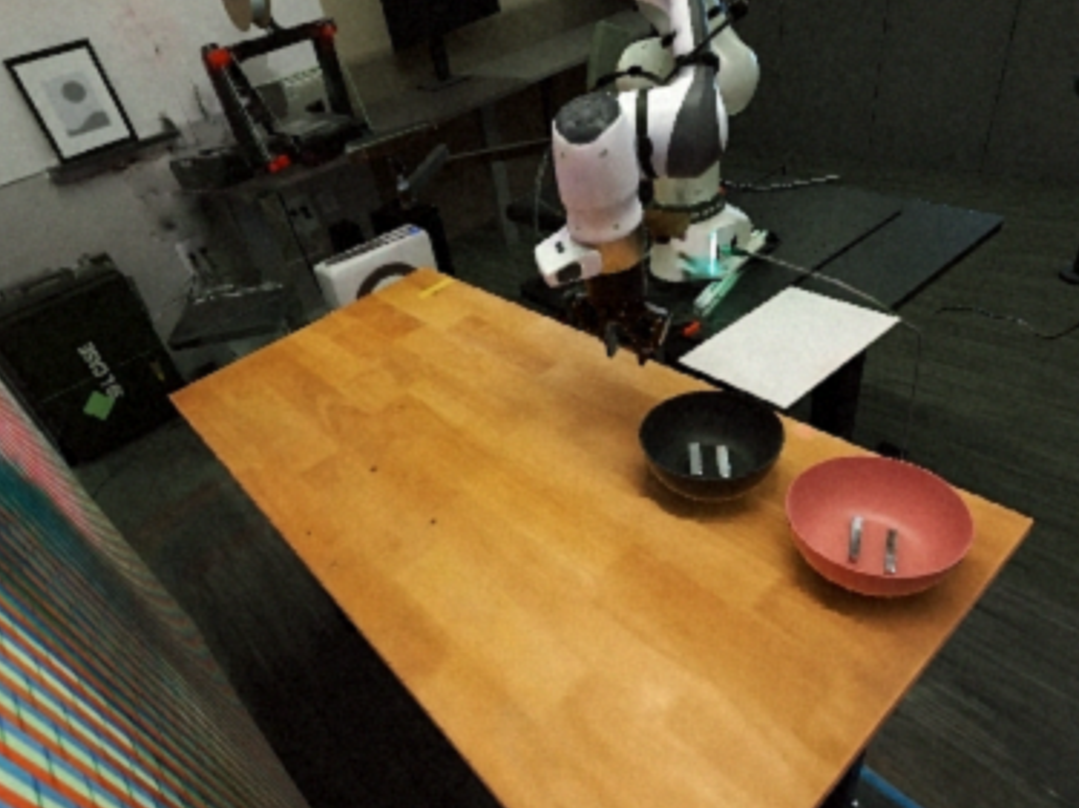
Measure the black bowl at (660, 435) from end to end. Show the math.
True span: about 17.0 cm
Edges: (641, 445), (782, 445)
Apparent span = 782 - 641 = 141 px
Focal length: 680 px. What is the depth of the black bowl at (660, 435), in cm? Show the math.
Distance from the camera = focal length * true span / apparent span = 680 * 17.0 / 141 = 82.0 cm
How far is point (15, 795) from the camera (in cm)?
38.2
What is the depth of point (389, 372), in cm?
121.6
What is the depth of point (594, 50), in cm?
200.4
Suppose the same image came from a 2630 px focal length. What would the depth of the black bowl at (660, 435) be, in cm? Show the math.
Distance from the camera = focal length * true span / apparent span = 2630 * 17.0 / 141 = 317.1 cm
